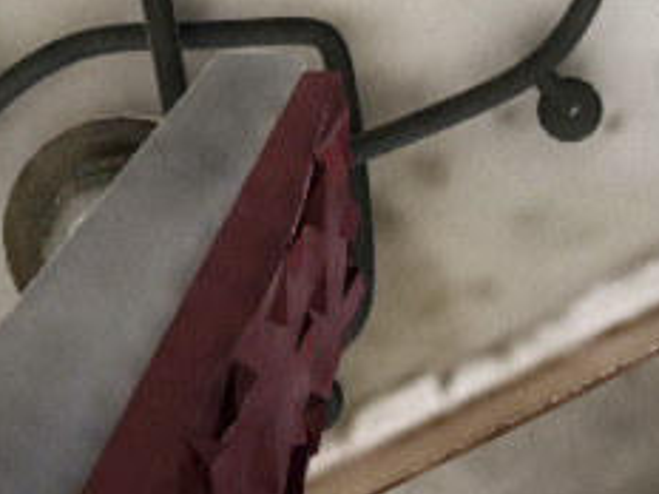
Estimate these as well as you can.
Q1. Distance, pixel (83, 200) to pixel (271, 38) in m?
A1. 0.021 m

Q2. Distance, pixel (137, 46) to pixel (83, 376) in m?
A2. 0.070 m

Q3. Distance, pixel (390, 310) to pixel (359, 97) in m?
A3. 0.020 m

Q4. What's the range from the camera to pixel (390, 310) in m?
A4. 0.116 m

Q5. Please report the distance between the lens and pixel (359, 97). I need it in m.
A5. 0.111 m

Q6. Can you tell how far pixel (83, 376) is from the camera in m?
A6. 0.046 m

